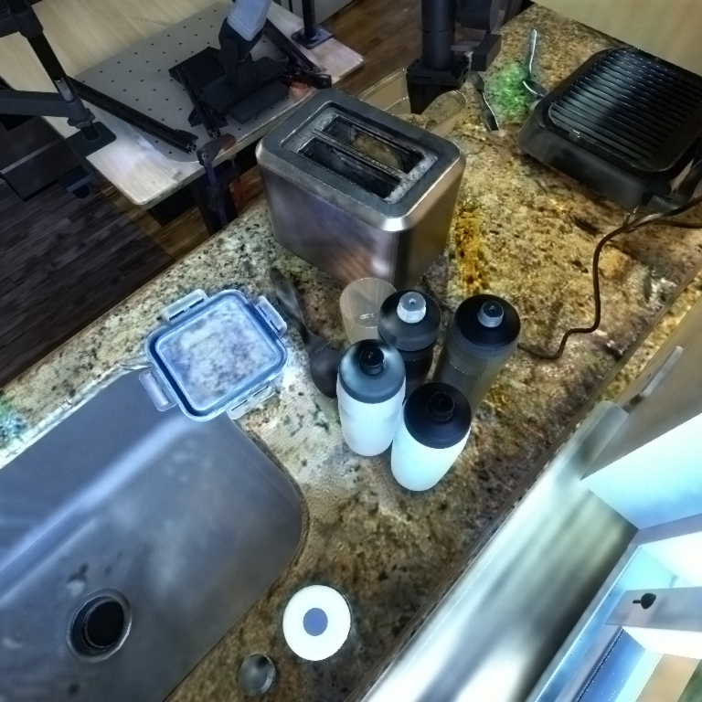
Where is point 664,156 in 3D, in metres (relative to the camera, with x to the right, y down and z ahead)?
(0.510, -0.316, 0.800)

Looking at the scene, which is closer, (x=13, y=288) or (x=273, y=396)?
(x=273, y=396)

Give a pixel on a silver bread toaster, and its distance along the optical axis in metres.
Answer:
[409,230], 0.614 metres

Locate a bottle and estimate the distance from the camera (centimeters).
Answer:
(412, 456), 50.8 centimeters

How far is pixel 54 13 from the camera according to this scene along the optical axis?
1312 mm

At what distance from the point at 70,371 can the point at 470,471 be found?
59.8 centimetres

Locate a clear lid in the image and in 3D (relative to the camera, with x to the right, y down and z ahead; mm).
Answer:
(224, 332), at (-195, -29, 757)

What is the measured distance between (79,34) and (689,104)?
1.41 metres

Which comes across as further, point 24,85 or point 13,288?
point 13,288

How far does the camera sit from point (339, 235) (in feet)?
2.22

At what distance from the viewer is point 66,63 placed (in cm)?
121.3

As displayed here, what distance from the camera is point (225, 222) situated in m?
1.20

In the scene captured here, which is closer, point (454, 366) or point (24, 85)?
point (454, 366)

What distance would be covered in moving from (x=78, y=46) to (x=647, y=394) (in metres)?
1.49

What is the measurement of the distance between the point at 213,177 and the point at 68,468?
655 millimetres

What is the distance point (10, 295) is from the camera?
1.90m

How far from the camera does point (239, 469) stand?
2.994 feet

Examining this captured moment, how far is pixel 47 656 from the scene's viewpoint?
0.78m

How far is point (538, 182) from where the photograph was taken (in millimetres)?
896

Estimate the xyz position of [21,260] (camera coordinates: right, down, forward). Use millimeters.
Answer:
(-1328, -363, 1980)
